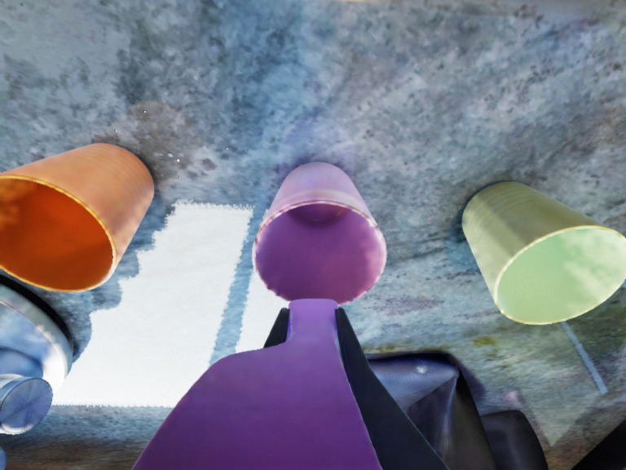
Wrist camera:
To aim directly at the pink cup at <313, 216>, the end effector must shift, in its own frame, down.
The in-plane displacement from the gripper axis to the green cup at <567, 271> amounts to 17.6 centimetres to the right and 4.0 centimetres down.
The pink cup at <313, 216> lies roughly 16.4 centimetres from the fingertips.
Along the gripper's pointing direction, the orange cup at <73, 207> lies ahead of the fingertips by 13.9 centimetres.
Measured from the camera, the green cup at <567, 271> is 23.0 centimetres away.
